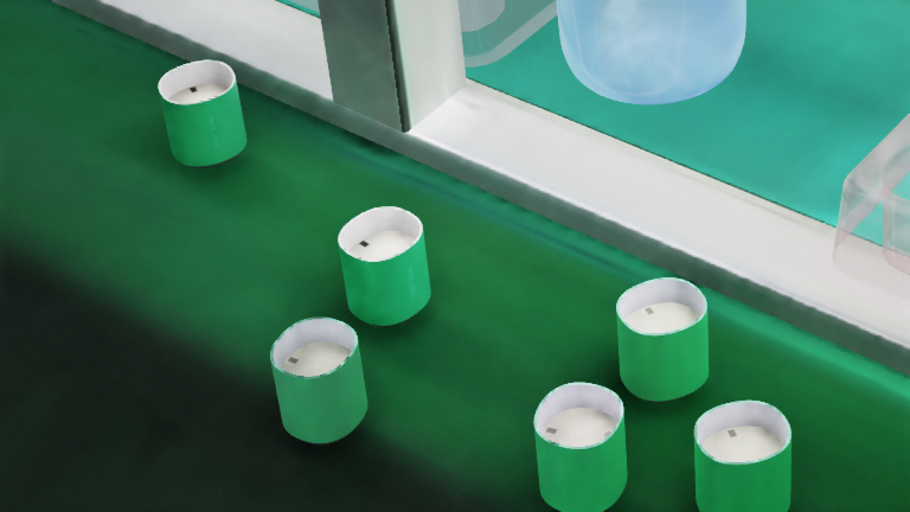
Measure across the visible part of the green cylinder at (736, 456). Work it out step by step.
Actual size ≈ 3.1 cm
Edge pixels: (694, 456), (791, 456)
Size in the image = 791 − 694 = 97 px
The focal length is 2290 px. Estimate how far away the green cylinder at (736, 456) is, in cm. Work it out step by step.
Distance from the camera = focal length × actual size / size in the image = 2290 × 3.1 / 97 = 73.2 cm
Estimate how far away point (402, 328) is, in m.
0.84
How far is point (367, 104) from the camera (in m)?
0.92
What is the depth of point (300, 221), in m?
0.90
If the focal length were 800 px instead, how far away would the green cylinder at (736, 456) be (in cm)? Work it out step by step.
Distance from the camera = focal length × actual size / size in the image = 800 × 3.1 / 97 = 25.6 cm
